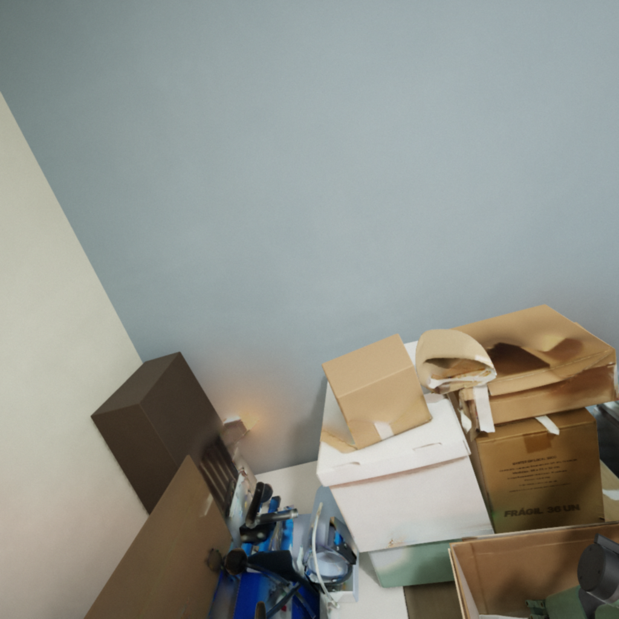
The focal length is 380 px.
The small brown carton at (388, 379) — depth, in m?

Roughly 0.688m.

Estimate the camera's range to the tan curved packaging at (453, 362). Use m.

Roughly 0.756m.

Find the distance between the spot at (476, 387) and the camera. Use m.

Roughly 0.718m.

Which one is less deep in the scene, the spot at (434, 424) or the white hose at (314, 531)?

The spot at (434, 424).

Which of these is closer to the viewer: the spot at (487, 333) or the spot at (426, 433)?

The spot at (426, 433).

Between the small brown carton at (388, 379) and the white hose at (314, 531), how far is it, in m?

Roughly 0.409m.

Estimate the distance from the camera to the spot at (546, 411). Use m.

Roughly 0.735m.

